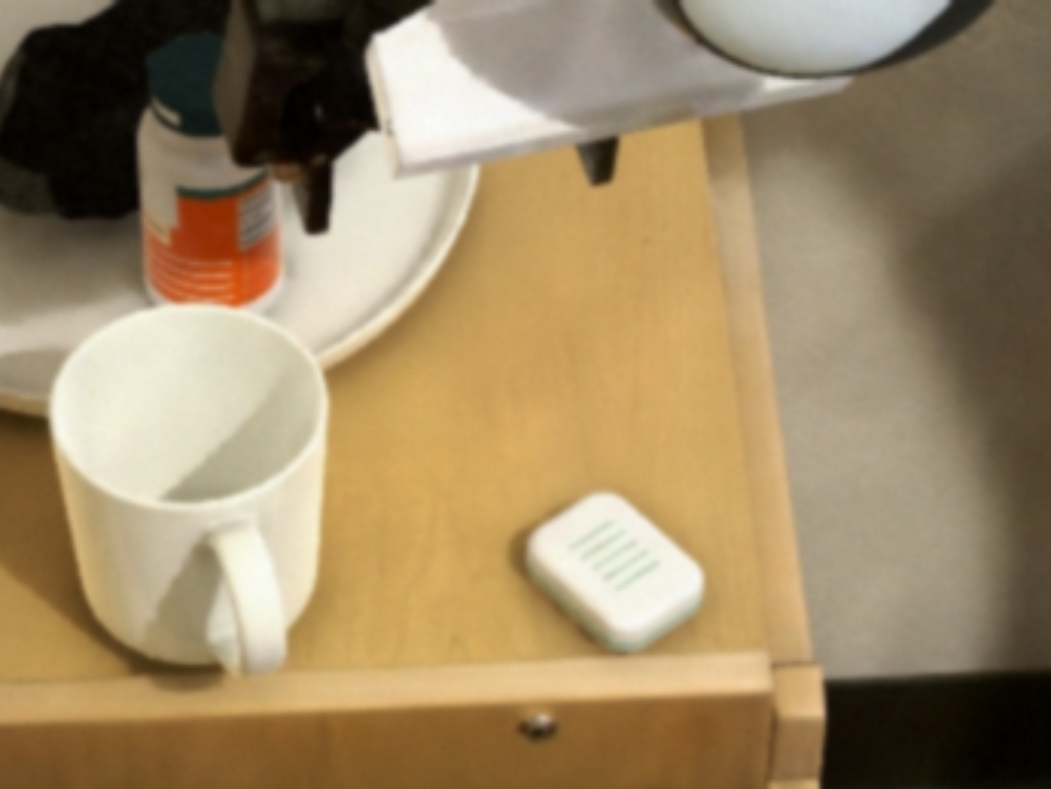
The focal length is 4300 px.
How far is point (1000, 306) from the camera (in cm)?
204.8
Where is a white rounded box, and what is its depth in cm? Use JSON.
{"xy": [622, 559], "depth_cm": 148.4}
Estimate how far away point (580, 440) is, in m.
1.544
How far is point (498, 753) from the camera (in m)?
1.482
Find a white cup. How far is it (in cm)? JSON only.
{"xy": [178, 418], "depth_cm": 148.0}
